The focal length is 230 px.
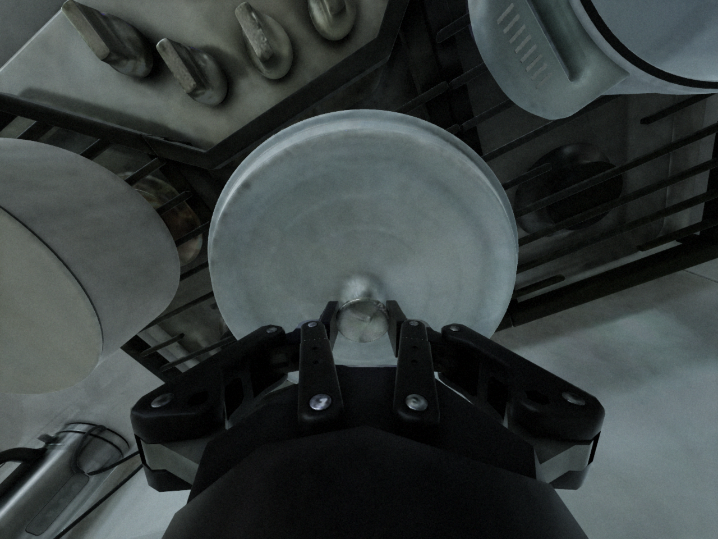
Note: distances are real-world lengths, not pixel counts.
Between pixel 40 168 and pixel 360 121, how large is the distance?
23.1 centimetres

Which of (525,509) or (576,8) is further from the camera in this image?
(576,8)

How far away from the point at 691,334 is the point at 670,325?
0.02m

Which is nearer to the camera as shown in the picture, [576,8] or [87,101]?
[576,8]

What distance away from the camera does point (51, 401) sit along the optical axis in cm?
46.3

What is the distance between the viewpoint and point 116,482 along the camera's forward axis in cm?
51.2

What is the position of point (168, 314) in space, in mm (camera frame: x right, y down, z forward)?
(-253, 59, 309)

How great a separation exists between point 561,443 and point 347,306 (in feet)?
0.34

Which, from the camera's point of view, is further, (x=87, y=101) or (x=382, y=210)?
(x=87, y=101)

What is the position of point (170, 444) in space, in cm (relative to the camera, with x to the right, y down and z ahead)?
(-5.2, 4.8, 6.4)

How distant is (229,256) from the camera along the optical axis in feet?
0.53

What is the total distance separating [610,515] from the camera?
0.20 metres

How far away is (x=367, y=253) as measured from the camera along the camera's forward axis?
6.62 inches

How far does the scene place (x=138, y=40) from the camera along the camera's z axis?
20.5 cm

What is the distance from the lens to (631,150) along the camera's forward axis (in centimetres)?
27.5

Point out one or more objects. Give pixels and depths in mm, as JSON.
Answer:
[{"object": "hob knob", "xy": [196, 67], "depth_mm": 201}, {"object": "white saucepan", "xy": [122, 272], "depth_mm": 187}, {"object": "stove grate", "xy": [305, 97], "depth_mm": 203}]

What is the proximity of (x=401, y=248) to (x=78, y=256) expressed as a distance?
22.3cm

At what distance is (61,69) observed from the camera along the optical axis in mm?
227
